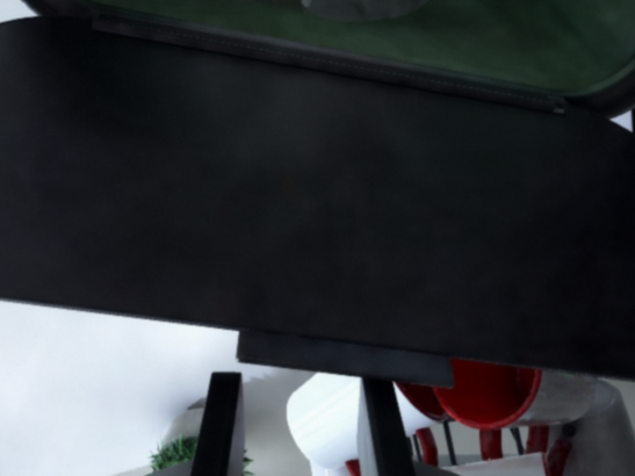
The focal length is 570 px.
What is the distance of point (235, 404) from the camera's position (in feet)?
0.383

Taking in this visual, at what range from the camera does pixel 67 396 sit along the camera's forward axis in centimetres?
67.6

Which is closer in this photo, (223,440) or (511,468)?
(223,440)

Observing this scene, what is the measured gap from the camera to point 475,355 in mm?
126

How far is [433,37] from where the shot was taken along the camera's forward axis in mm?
253

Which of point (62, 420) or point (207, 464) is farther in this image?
point (62, 420)

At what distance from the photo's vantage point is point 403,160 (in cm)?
17.0

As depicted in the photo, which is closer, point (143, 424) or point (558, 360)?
point (558, 360)

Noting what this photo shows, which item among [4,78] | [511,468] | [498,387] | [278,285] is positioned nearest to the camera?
[278,285]

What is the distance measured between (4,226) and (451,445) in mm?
405

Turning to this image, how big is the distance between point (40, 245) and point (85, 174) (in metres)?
0.025

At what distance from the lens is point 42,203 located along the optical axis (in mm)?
130

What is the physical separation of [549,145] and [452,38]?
8.9 cm

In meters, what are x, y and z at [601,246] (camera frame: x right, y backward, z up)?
(0.079, -0.162, -0.002)

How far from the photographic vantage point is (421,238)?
14.9 centimetres

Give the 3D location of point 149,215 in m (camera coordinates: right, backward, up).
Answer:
(-0.040, -0.135, 0.005)

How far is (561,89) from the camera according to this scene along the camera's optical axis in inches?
8.82

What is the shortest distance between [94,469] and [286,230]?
0.780 metres

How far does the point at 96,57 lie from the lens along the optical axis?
0.174 meters

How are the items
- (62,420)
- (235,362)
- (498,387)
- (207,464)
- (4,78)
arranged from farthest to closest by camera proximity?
(62,420) > (235,362) > (498,387) > (4,78) > (207,464)

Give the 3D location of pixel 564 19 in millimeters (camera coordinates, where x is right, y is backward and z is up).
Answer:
(115, -269, 102)

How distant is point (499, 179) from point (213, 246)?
0.301 feet
